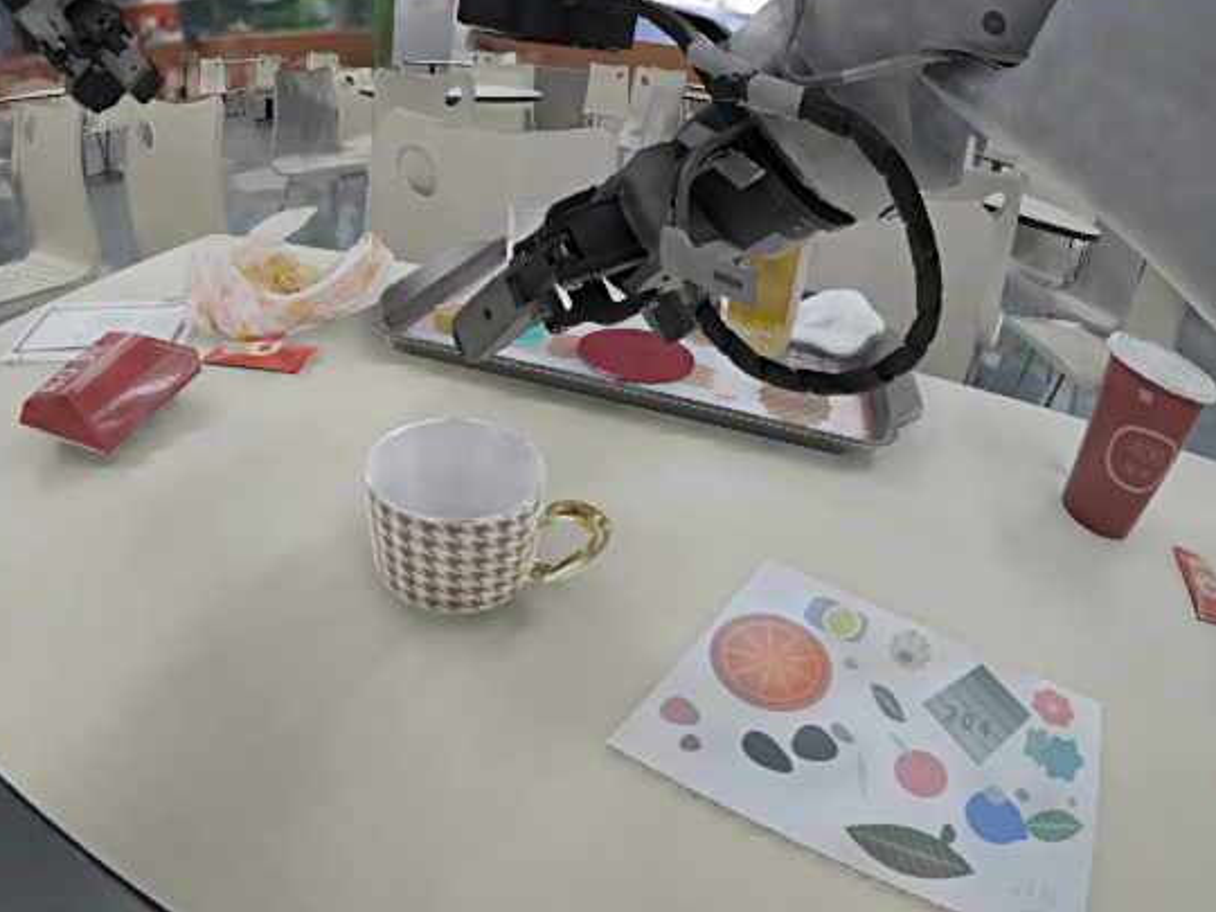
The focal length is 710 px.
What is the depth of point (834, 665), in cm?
28.8
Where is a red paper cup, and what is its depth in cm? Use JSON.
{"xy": [1149, 446], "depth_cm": 32.6}
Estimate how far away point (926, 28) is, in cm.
12.6
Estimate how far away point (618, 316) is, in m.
0.245
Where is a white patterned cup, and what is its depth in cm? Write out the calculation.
Position in the image: (440, 476)
Endpoints: (445, 419), (513, 595)
Span in pixels = sqrt((513 - 445)^2 + (595 - 419)^2) = 189 px
True span: about 9.0 cm
Distance from the camera = focal length * true span / span in pixels = 710 * 9.0 / 189 = 33.8 cm
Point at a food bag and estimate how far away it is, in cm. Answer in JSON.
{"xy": [246, 302], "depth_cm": 51.5}
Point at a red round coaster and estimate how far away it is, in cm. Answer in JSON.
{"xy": [611, 356], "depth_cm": 52.9}
